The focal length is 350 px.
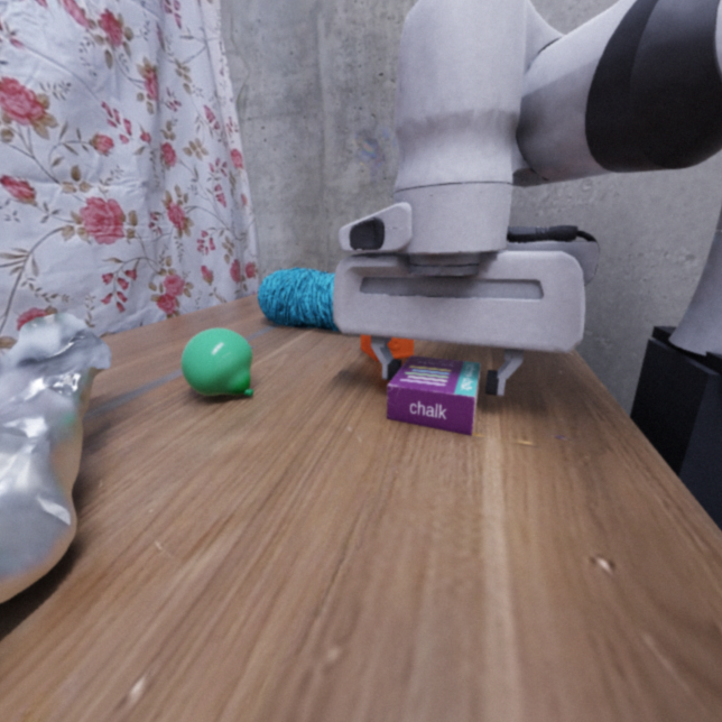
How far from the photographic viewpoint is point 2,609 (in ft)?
0.504

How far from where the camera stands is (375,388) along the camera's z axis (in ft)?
1.238

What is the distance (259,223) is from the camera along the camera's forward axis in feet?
3.690

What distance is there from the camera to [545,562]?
186 mm

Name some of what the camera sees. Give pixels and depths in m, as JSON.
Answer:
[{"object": "green balloon", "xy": [214, 358], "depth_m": 0.319}, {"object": "teal yarn skein", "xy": [296, 293], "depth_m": 0.578}]

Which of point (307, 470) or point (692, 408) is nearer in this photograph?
point (307, 470)

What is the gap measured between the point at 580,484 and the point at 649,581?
0.066 meters

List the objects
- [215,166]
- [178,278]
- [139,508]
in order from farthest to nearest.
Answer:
[215,166], [178,278], [139,508]

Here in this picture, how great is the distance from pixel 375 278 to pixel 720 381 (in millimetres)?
410

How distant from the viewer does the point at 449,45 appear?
0.209 meters

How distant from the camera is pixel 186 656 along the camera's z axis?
0.141 metres

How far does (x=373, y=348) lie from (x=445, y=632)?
22.1 cm

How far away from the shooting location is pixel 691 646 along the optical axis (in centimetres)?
15.3

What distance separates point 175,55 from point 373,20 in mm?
504

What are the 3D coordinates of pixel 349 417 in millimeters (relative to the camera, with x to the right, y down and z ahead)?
(-13, 49, 319)

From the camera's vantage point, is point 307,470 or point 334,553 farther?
point 307,470

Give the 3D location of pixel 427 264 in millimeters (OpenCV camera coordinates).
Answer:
(50, -77, 272)

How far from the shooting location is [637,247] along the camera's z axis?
0.870m
